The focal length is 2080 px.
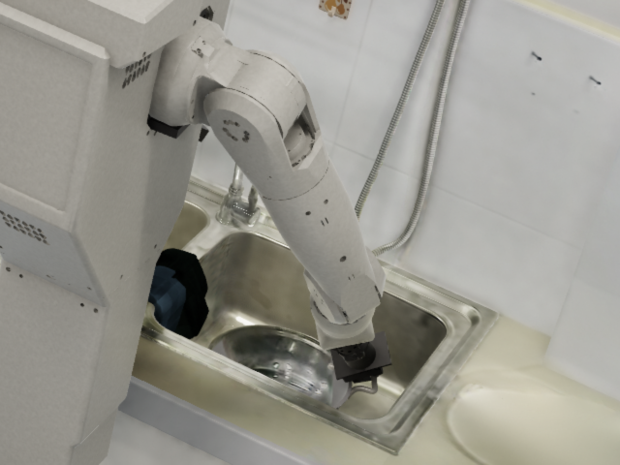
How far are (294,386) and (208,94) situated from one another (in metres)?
1.128

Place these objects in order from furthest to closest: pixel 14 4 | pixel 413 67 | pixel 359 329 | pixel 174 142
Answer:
pixel 413 67 > pixel 359 329 > pixel 174 142 > pixel 14 4

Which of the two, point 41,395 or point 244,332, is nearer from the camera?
point 41,395

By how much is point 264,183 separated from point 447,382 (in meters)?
0.832

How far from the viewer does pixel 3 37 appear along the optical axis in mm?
2675

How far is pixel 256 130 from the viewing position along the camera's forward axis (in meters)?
2.792

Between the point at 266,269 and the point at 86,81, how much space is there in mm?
1293

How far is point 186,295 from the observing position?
3.690 meters

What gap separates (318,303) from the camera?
127.15 inches

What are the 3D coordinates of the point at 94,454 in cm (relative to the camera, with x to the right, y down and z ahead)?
(-34.0, 35.1, 327.9)

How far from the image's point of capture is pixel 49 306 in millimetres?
3061

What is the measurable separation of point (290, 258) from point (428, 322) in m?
0.288

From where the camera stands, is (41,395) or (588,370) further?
(588,370)

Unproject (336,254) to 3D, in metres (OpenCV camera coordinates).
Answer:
(0.038, 0.031, 2.990)

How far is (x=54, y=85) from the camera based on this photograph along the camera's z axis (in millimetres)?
2674

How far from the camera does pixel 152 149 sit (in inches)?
114.67

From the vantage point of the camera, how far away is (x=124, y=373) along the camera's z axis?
3.215 m

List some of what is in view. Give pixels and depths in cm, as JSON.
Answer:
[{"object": "chrome tap lever", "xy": [249, 214], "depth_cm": 383.9}, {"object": "metal shower hose", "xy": [458, 20], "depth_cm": 357.7}]
